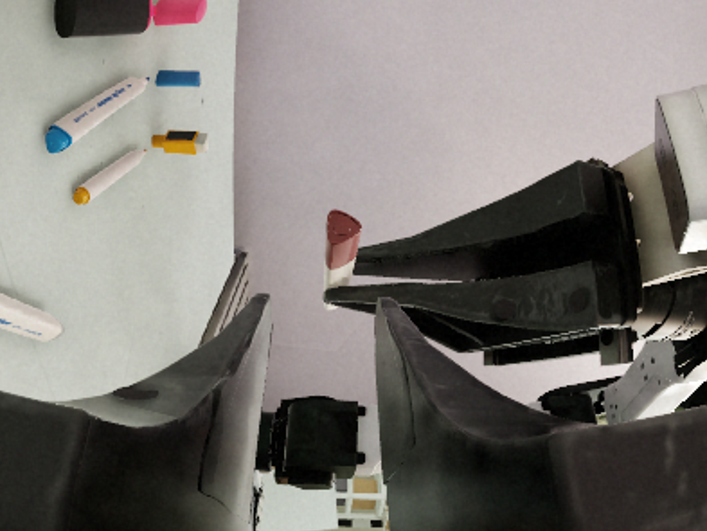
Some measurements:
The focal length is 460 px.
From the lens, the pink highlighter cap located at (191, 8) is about 253 millimeters away.
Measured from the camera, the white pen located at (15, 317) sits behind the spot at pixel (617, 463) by 108 millimeters.
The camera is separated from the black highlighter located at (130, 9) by 193 millimeters.
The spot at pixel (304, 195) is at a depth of 654 millimeters.
